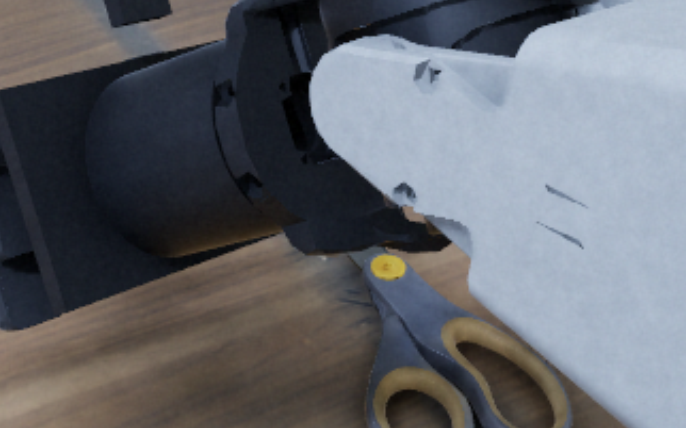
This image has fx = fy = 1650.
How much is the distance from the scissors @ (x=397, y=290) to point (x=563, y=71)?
~354 mm
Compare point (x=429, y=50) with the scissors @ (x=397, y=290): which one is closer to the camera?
point (x=429, y=50)
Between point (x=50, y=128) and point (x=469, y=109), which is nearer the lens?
point (x=469, y=109)
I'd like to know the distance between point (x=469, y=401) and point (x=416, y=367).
~26 mm
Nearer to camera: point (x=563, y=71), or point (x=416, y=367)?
point (x=563, y=71)
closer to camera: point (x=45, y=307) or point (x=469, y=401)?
point (x=45, y=307)
